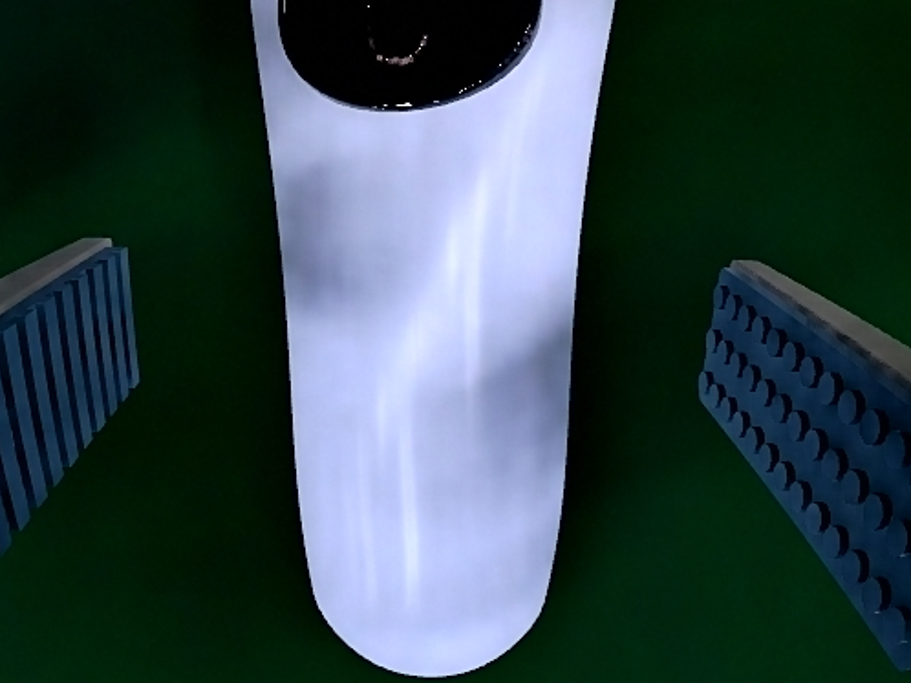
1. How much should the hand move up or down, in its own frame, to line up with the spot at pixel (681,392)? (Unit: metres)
down: 0.026
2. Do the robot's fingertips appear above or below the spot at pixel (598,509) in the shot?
above
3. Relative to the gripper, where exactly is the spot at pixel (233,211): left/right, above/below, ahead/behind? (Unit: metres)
left: 0.042 / up: 0.001 / forward: 0.057
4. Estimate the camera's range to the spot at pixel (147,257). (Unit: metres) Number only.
0.162
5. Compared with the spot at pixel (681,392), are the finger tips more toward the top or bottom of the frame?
top
